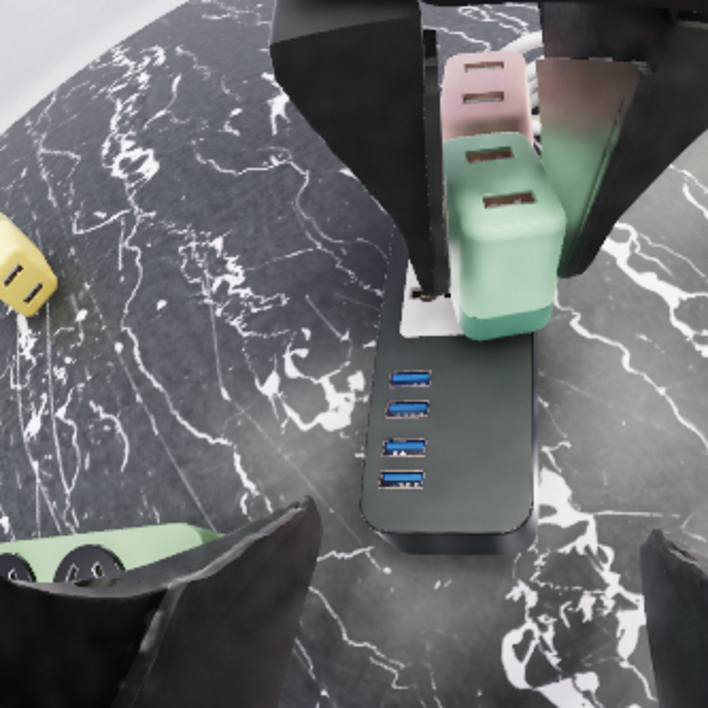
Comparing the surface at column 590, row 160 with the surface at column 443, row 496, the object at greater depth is the surface at column 443, row 496.
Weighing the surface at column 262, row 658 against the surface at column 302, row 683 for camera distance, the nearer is the surface at column 262, row 658.
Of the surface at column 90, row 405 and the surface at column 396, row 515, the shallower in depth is the surface at column 396, row 515.
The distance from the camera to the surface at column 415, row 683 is 16.1 cm.
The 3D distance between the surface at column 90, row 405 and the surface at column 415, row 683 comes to 18.1 cm.
